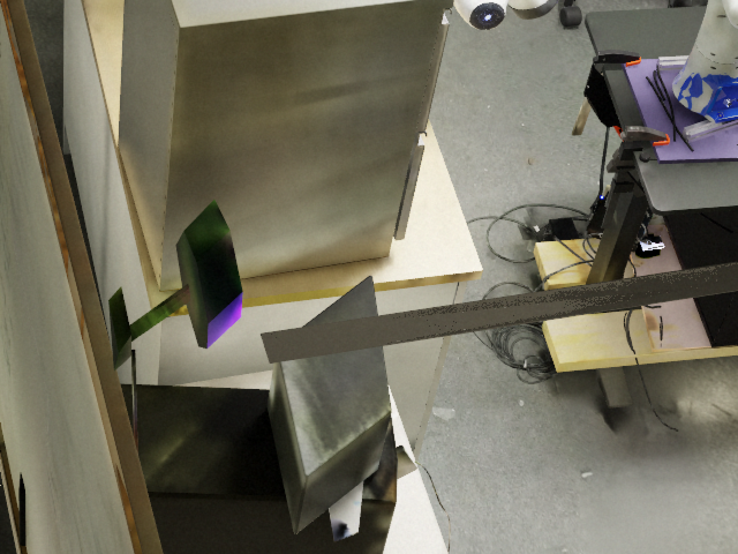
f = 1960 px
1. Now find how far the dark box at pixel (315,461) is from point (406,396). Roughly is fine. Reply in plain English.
The real-world distance between point (406,396) and the dark box at pixel (315,461) is approximately 1.1 meters.
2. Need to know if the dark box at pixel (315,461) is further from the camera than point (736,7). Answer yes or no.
No
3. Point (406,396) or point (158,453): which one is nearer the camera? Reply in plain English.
Of point (406,396) and point (158,453), the one in front from the camera's view is point (158,453).
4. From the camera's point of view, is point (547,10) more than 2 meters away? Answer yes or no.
Yes
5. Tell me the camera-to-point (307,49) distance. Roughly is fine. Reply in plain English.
From where the picture was taken, point (307,49) is about 3.3 meters away.
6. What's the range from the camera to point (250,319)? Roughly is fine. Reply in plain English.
From the viewpoint of this photo, point (250,319) is 3.8 meters away.
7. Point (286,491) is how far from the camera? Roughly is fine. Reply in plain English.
Point (286,491) has a depth from the camera of 3.2 meters.
